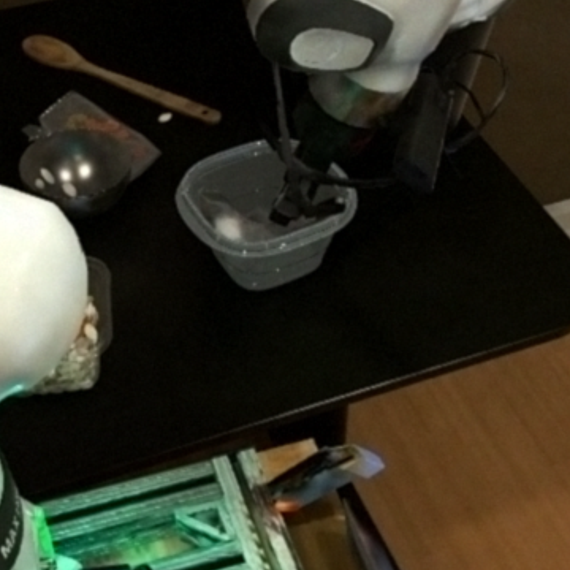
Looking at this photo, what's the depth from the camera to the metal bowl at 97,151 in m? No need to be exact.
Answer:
That's 1.3 m.
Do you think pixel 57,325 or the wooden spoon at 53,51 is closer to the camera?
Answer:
That would be pixel 57,325.
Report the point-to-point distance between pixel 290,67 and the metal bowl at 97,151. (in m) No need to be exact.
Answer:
It's about 0.4 m.
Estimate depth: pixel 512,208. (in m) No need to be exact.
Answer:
Around 1.3 m.
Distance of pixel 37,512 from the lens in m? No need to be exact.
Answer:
0.8 m or so.
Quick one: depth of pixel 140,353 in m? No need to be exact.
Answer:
Looks like 1.1 m.
